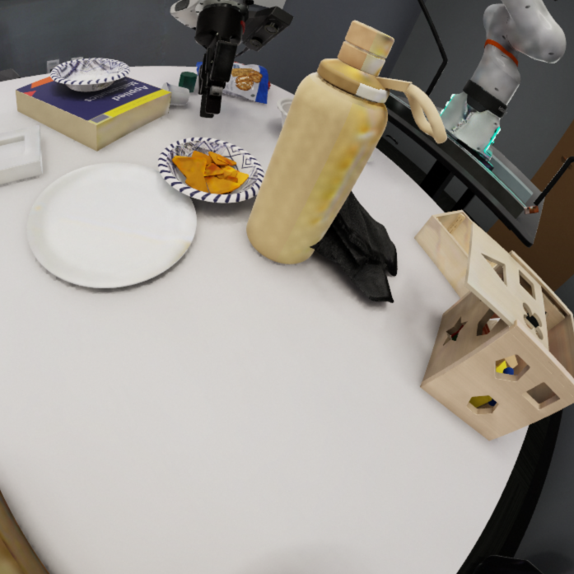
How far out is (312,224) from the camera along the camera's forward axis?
31.6 centimetres

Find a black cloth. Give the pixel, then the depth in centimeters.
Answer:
(343, 246), 37.0 centimeters

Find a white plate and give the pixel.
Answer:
(116, 210)

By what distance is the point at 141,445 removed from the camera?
207mm

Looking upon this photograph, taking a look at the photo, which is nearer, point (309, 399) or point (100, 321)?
point (100, 321)

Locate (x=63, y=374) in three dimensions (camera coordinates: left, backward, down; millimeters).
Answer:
(182, -209, 79)

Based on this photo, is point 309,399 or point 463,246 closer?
point 309,399

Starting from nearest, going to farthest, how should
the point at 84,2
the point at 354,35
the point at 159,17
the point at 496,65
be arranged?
the point at 354,35 < the point at 496,65 < the point at 84,2 < the point at 159,17

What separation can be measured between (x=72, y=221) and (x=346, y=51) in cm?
33.1

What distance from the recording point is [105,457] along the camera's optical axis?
18.9 cm

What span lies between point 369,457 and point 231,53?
50.2 cm

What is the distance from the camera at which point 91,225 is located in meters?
0.297

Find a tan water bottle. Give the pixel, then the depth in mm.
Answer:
[291,184], 282 mm

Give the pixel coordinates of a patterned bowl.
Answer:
[91,70]

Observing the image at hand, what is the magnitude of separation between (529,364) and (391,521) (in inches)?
7.63

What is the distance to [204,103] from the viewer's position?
409 millimetres

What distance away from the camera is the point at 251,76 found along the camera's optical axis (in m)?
0.621

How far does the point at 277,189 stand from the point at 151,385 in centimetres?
21.4

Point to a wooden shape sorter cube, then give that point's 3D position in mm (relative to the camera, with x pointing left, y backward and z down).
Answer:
(550, 369), at (-255, -225, 89)

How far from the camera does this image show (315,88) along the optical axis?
220 millimetres

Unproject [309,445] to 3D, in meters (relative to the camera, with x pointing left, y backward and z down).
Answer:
(-0.022, -0.256, 0.142)

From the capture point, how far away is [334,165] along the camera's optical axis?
0.258 metres
